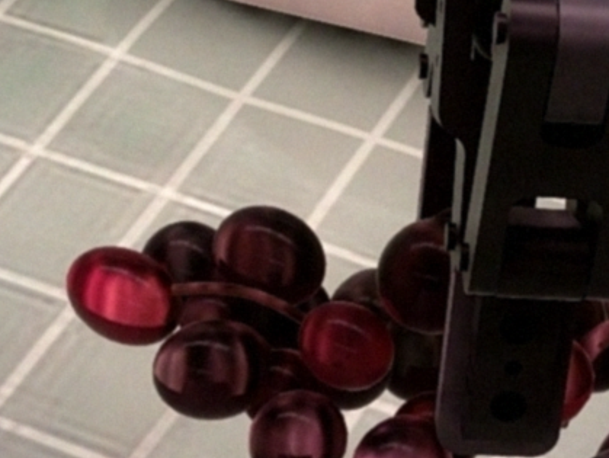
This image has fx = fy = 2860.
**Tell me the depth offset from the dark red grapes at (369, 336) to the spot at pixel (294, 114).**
26.8 cm

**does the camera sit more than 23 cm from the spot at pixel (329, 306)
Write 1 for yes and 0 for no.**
1

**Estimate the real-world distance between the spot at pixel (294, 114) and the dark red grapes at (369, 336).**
27.3 cm

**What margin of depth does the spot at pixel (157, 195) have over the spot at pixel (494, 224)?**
30.0 cm

